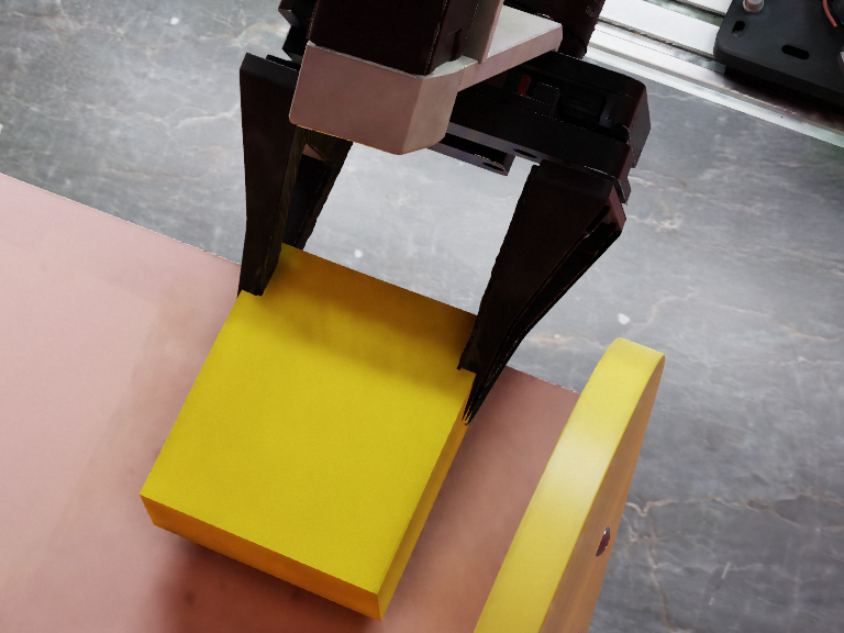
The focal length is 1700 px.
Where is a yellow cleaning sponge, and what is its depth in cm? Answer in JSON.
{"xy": [274, 454], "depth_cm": 45.7}
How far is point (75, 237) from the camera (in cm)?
52.9
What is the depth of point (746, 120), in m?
0.98
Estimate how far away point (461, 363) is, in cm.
46.2
